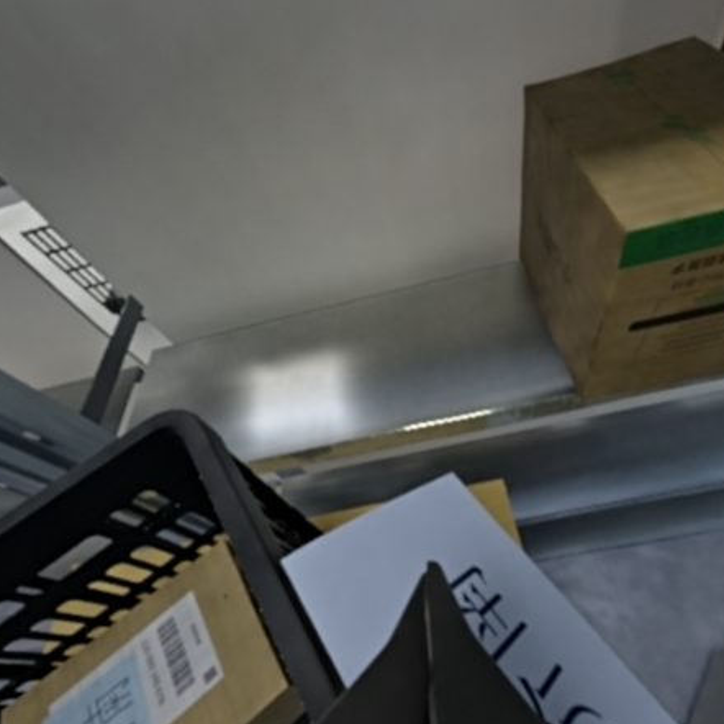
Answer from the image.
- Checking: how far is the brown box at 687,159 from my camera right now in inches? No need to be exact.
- approx. 9 inches
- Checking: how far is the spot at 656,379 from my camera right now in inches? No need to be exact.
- approx. 12 inches
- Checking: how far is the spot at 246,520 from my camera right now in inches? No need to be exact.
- approx. 8 inches
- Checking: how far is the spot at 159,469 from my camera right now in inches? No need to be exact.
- approx. 11 inches
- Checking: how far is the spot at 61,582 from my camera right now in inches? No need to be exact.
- approx. 12 inches
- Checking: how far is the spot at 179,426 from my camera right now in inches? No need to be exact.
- approx. 11 inches
